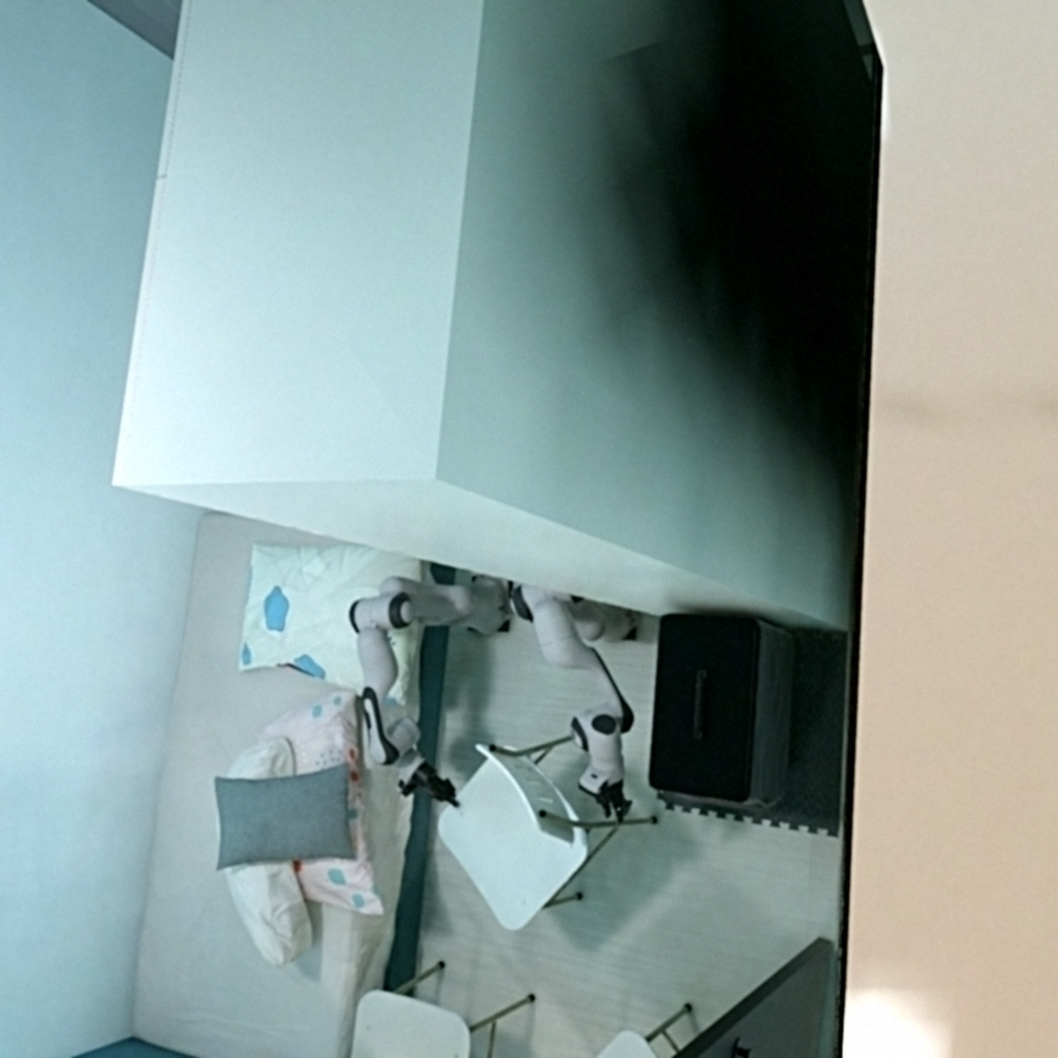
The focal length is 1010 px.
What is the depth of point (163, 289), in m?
1.401
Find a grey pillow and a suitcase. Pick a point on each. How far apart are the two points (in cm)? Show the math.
Grey pillow: pixel (318, 798), depth ~ 315.7 cm
Suitcase: pixel (705, 736), depth ~ 252.8 cm
Offset across the image ~ 114.5 cm
Depth offset = 315.7 - 252.8 = 62.9 cm
Total distance = sqrt(offset across the image**2 + depth offset**2) = sqrt(114.5**2 + 62.9**2) = 130.6 cm
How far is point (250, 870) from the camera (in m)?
3.171
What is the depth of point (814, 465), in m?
2.684
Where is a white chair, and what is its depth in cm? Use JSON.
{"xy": [506, 828], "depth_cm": 311.3}
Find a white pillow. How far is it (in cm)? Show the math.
Position in the image: (281, 901)
Opposite edges: (242, 921), (304, 903)
Size in the image = sqrt((304 - 242)**2 + (921 - 903)**2) = 65 px
Real size ~ 19.3 cm
Distance from the camera = focal length * real size / size in the image = 1010 * 19.3 / 65 = 299.9 cm
